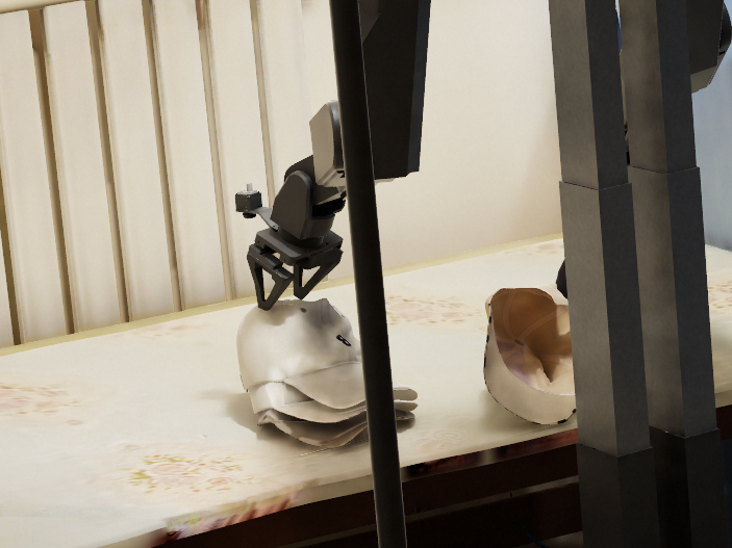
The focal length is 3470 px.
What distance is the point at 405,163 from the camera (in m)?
3.98

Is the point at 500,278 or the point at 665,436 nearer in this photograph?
the point at 665,436

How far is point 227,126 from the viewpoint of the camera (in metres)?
5.04

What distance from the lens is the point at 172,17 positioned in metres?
4.97

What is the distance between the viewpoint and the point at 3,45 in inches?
191.82

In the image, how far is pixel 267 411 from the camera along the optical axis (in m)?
4.32

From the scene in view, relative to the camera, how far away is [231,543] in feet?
13.45

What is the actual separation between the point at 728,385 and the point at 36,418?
89.4 centimetres

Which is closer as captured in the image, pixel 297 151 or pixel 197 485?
pixel 197 485

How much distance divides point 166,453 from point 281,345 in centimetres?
19.7

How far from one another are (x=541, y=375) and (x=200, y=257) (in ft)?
2.63

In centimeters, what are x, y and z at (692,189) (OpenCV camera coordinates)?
(36.4, -9.4, 386.0)

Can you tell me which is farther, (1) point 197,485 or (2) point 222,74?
(2) point 222,74

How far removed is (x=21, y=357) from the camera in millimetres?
4808

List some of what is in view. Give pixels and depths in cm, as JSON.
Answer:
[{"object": "white cap", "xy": [333, 375], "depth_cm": 429.4}]

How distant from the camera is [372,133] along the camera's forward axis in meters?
3.94

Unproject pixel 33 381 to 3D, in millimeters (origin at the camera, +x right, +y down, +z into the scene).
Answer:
(-448, 145, 4677)

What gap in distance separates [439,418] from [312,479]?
0.27 meters
